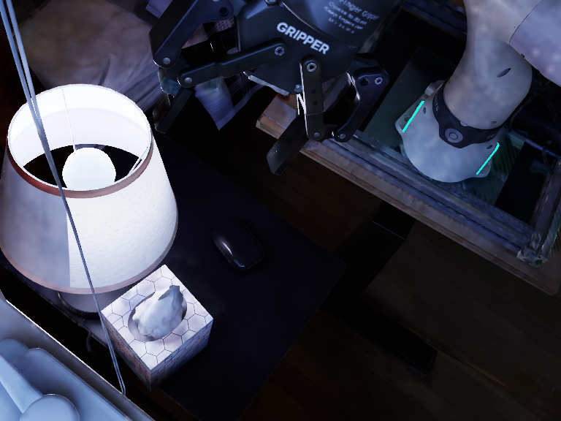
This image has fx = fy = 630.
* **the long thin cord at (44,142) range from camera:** 26.8 centimetres
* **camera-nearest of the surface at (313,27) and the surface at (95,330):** The surface at (313,27)
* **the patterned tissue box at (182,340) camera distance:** 87.6 centimetres
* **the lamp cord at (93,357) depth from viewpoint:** 97.7 centimetres
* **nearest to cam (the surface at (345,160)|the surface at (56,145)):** The surface at (56,145)
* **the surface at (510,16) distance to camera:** 82.0 centimetres
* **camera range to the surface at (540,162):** 122.6 centimetres
